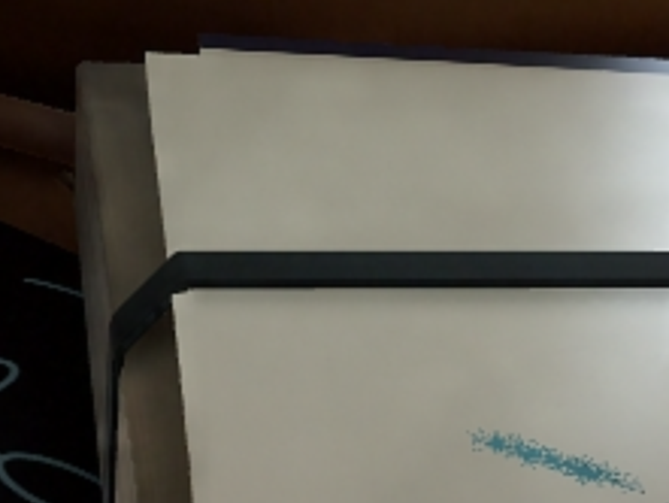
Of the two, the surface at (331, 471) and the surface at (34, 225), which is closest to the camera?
the surface at (331, 471)
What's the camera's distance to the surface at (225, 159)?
about 10 cm
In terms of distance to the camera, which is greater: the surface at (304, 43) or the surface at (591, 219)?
the surface at (304, 43)
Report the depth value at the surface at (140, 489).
about 6 cm
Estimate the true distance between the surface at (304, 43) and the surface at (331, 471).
about 8 cm
